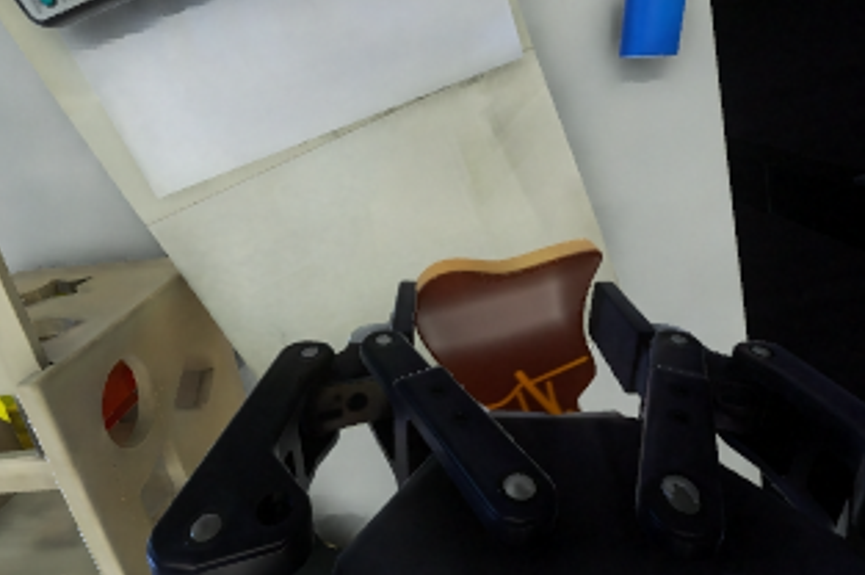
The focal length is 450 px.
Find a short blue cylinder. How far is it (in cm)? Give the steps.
Position in the image: (653, 37)
Endpoints: (622, 18), (682, 25)
Size in pixels = √((682 − 622)² + (25 − 18)²) = 60 px
True size ≈ 3.1 cm
Depth = focal length × true size / size in pixels = 450 × 3.1 / 60 = 23.2 cm
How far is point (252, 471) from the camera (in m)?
0.079
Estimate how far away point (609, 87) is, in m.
0.276
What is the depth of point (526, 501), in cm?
6.8
